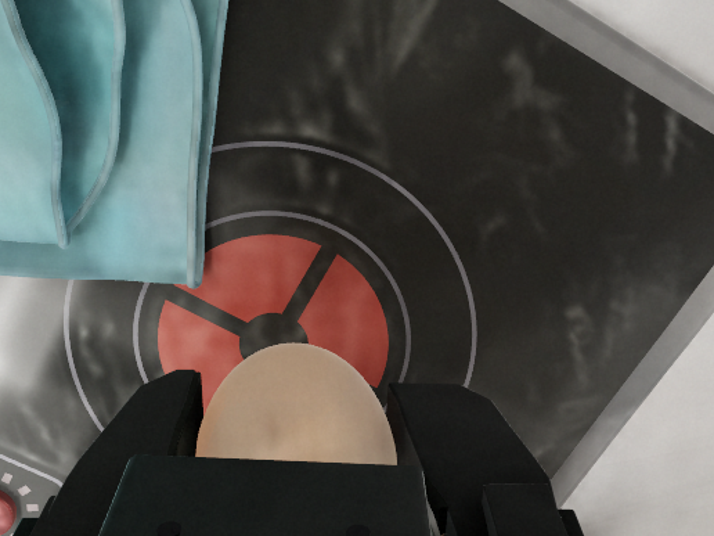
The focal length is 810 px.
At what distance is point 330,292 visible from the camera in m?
0.177

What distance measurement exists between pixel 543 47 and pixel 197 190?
75 millimetres

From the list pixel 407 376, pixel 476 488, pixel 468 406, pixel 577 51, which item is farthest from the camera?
pixel 407 376

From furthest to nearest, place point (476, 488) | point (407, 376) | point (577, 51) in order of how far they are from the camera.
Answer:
point (407, 376)
point (577, 51)
point (476, 488)

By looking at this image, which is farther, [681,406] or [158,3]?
[681,406]

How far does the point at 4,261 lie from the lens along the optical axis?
0.167 m

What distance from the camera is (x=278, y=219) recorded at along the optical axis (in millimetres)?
171

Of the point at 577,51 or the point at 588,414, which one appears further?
the point at 588,414

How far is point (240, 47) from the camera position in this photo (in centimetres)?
15.9

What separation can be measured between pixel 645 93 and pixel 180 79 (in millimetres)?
92

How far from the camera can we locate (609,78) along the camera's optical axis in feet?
0.537

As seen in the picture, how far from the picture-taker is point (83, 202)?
0.533ft

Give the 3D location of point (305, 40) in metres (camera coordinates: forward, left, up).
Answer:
(0.159, 0.010, 0.044)

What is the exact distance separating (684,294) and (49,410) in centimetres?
14.5

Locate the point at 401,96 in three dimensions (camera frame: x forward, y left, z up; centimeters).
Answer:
(16.3, -0.9, 3.4)

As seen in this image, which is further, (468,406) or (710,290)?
(710,290)

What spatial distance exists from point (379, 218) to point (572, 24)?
54mm

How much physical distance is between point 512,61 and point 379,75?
2.6 cm

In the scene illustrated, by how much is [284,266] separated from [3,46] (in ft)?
0.229

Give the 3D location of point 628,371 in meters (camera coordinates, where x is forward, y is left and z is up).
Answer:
(0.186, -0.062, -0.024)

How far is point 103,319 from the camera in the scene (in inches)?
6.98

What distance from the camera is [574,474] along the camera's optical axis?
0.195 m

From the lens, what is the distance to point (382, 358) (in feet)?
0.600
